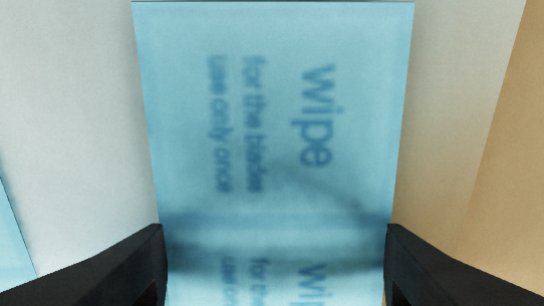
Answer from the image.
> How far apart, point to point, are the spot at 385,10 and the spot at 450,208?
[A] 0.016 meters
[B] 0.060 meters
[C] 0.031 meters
[B] 0.060 meters
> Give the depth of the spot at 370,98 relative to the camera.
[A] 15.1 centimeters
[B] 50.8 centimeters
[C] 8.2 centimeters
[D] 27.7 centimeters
[A] 15.1 centimeters
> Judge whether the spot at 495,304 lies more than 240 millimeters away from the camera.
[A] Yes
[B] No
[B] No
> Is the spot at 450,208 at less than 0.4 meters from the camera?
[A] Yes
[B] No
[A] Yes
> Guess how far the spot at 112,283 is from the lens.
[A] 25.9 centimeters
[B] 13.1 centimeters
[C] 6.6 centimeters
[B] 13.1 centimeters
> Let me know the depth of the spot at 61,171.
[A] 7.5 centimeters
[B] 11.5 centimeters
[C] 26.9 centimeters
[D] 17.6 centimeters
[D] 17.6 centimeters
